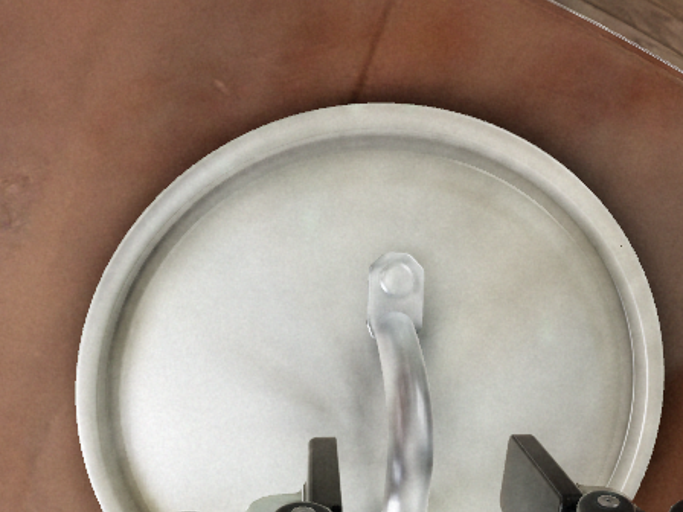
Please report the distance between the lens and the spot at pixel (x=470, y=220). Answer in cm. Just the number.
19.4

The spot at pixel (x=485, y=378) — depth, in cm? Just the number.
19.3

What's the distance to the spot at pixel (x=89, y=511) from the camera position, in cm? Just the number.
20.5

